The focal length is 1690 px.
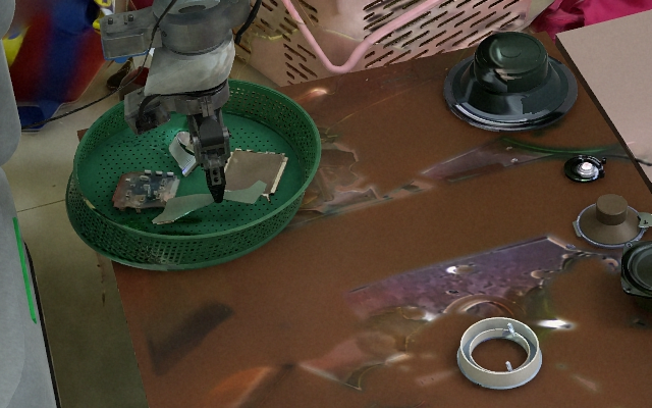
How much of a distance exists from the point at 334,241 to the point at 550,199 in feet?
0.79

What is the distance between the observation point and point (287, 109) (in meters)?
1.92

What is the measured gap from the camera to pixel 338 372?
166.1cm

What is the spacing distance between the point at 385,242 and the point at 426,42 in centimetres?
55.2

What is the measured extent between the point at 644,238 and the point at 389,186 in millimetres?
284

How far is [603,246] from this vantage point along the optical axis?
1767 millimetres

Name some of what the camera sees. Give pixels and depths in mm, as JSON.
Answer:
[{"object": "small round speaker", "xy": [618, 217], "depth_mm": 1765}, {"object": "flat irregular fragment", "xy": [186, 202], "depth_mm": 1816}, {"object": "pink plastic basket", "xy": [334, 27], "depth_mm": 2109}]

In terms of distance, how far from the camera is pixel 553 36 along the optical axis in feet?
7.69

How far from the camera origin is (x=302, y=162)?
74.48 inches

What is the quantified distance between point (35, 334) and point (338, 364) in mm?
304

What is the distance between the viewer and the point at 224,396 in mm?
1647

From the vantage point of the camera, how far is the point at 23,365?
1614mm

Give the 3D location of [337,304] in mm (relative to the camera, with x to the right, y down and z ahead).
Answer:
(12, 103, 1732)

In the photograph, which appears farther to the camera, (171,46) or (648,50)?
(648,50)

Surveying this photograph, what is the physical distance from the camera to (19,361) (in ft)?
5.30

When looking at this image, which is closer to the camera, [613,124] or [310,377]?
[310,377]

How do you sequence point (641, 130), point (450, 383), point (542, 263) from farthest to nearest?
point (641, 130) → point (542, 263) → point (450, 383)

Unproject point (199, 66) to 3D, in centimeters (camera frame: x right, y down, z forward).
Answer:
(-12.4, -13.4, 165.6)
